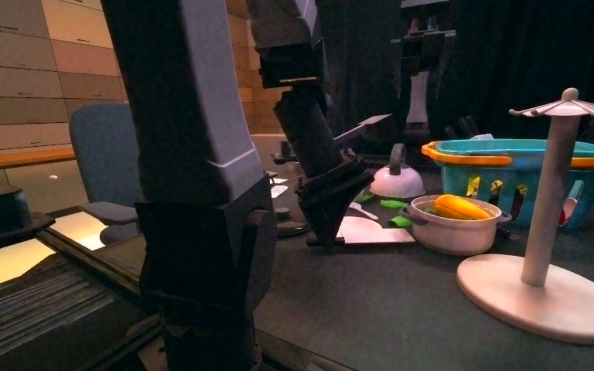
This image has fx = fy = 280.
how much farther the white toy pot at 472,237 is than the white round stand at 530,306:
0.099 metres
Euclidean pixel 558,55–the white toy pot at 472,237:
0.838 metres
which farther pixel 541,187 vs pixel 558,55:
pixel 558,55
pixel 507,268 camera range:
0.323 metres
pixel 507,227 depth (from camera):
0.465 metres
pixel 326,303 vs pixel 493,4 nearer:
pixel 326,303
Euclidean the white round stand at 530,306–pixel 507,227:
0.245 metres
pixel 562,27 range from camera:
0.799 metres
